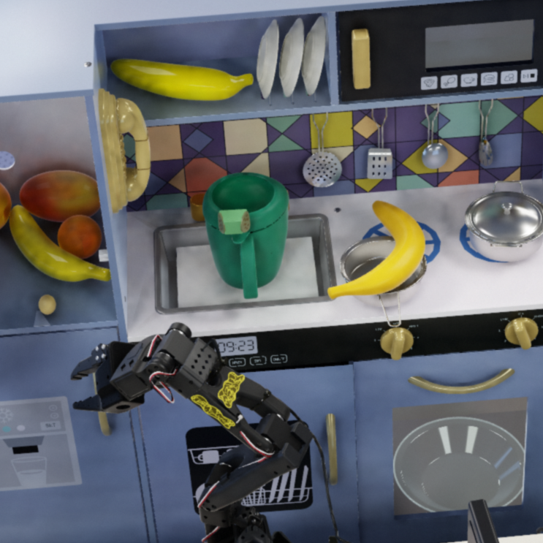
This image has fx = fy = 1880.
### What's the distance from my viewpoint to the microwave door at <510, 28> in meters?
2.06 m

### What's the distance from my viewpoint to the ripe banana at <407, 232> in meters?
2.16 m

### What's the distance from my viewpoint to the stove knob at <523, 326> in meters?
2.16 m

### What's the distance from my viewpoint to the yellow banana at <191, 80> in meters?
2.09 m

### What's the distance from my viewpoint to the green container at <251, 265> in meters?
2.13 m

